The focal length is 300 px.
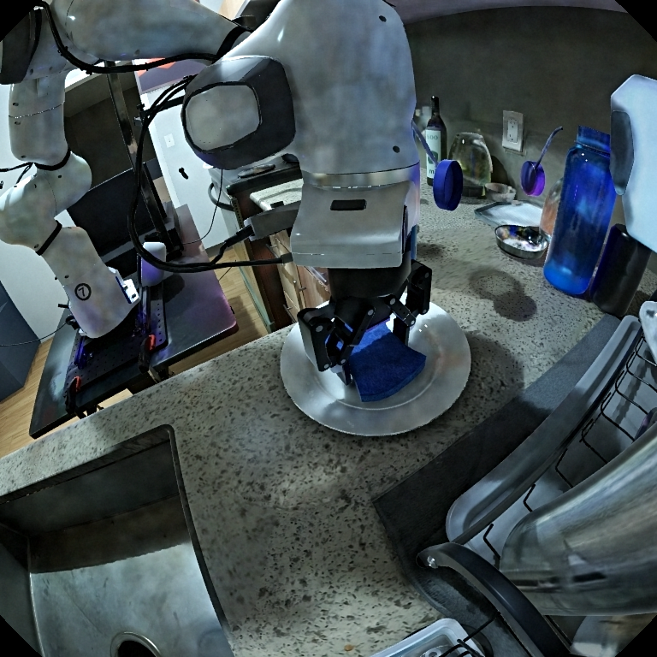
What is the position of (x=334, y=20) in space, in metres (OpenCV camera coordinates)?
(0.003, -0.167, 0.101)

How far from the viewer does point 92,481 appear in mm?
297

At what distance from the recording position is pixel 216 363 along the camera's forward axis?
1.269ft

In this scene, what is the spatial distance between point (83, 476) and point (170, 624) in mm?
249

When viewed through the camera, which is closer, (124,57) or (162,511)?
(124,57)

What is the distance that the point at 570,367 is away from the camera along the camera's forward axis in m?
0.288

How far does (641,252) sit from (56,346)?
133.3 cm

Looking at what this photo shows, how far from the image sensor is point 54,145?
0.967 ft

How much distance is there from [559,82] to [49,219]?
45.22 inches

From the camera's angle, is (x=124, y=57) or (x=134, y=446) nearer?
(x=124, y=57)

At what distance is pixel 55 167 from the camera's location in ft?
1.081

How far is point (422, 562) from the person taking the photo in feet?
0.581

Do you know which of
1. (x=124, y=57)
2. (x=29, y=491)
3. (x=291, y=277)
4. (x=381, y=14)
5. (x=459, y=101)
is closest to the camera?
(x=381, y=14)

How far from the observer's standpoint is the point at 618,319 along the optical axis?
0.322 meters

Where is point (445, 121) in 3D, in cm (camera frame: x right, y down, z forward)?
(39.3, -69.5, 79.1)

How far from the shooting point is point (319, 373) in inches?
13.53

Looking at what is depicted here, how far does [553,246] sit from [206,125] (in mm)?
495
